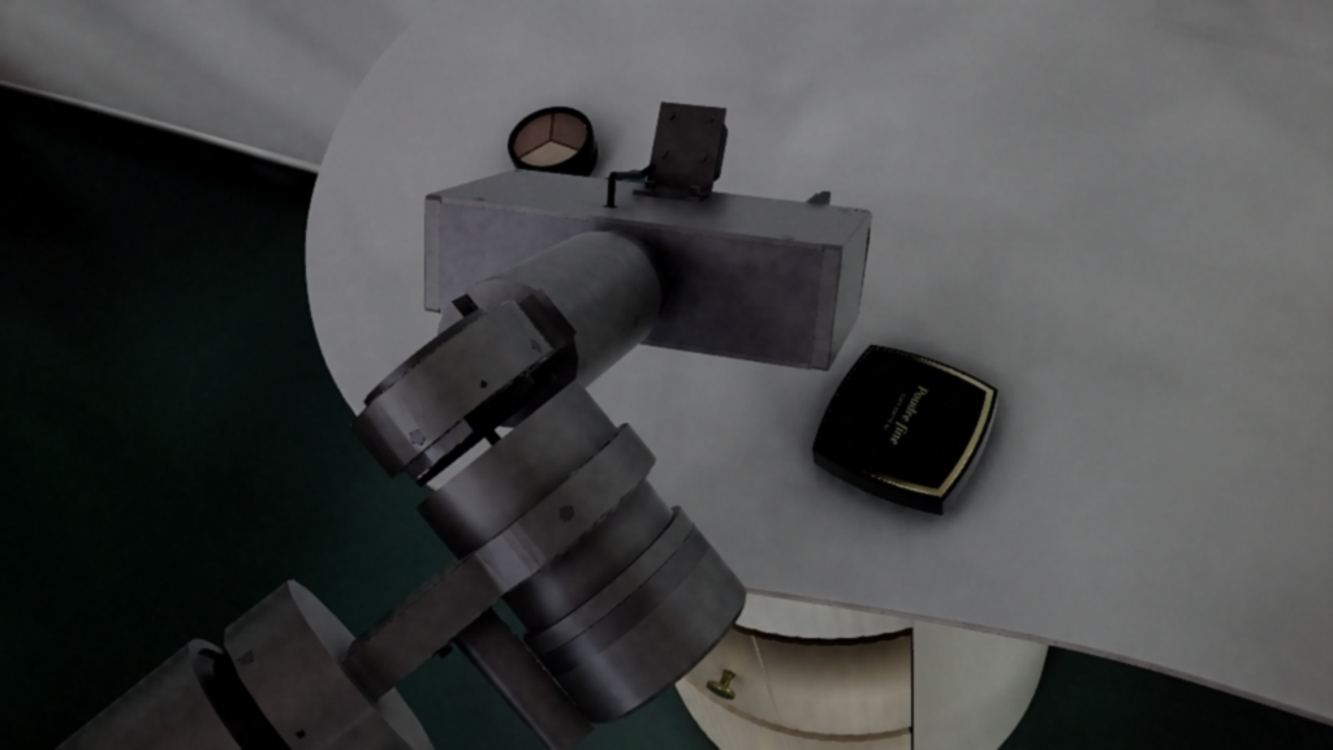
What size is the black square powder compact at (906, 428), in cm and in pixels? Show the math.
True span ~ 7.1 cm
Opposite edges: (831, 398), (979, 457)
Span in pixels = sqrt((979 - 831)**2 + (457 - 398)**2) = 159 px
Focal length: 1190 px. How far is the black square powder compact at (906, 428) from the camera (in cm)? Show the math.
Distance = focal length * true span / span in pixels = 1190 * 7.1 / 159 = 53.1 cm
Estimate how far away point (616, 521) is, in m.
0.279
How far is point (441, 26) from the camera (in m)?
0.773
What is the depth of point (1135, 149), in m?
0.620
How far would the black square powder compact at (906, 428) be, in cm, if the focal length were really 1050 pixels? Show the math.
Distance = focal length * true span / span in pixels = 1050 * 7.1 / 159 = 46.9 cm
